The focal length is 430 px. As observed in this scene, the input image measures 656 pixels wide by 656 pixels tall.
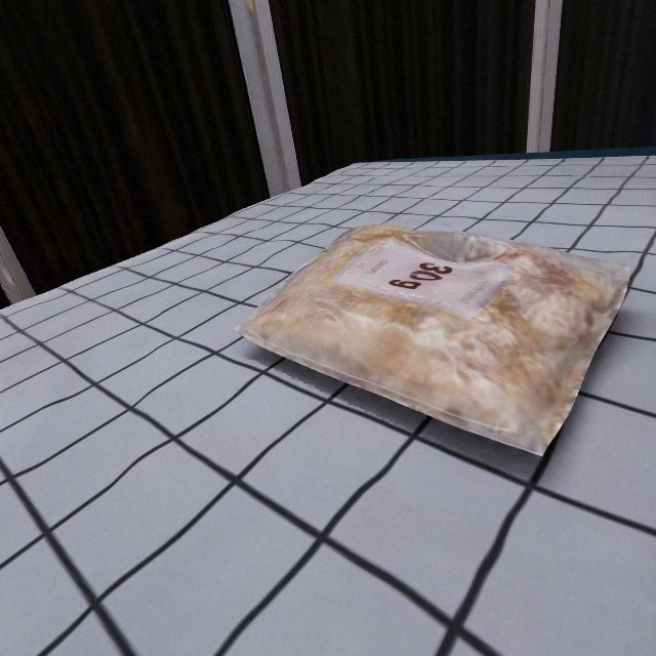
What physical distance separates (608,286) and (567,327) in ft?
0.10

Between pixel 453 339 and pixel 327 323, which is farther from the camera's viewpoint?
pixel 327 323

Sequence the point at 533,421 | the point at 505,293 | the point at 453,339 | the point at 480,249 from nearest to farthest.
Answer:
the point at 533,421
the point at 453,339
the point at 505,293
the point at 480,249

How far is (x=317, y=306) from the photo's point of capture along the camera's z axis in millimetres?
187

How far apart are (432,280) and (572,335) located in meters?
0.06

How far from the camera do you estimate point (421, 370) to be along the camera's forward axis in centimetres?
15.3

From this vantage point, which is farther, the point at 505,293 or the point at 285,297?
the point at 285,297

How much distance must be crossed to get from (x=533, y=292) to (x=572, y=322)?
18 mm

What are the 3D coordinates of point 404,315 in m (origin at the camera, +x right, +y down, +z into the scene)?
(0.029, -0.005, 0.167)

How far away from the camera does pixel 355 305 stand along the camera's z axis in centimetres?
17.7

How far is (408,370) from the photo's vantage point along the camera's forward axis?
155mm

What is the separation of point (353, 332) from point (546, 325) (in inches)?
2.92

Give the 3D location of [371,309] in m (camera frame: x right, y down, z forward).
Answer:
(0.018, -0.008, 0.175)

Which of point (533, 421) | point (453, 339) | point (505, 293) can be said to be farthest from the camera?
point (505, 293)

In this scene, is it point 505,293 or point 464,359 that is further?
point 505,293

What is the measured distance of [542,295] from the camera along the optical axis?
171mm

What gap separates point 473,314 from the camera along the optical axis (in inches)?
6.44

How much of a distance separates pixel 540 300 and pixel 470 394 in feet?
0.19

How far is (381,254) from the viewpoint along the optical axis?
0.691 ft

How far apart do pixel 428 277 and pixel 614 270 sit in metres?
0.08

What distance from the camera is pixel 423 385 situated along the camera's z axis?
5.86 inches

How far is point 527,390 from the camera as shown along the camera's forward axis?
0.14m

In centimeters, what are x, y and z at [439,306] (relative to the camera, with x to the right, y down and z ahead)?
(4.3, -0.8, 16.6)
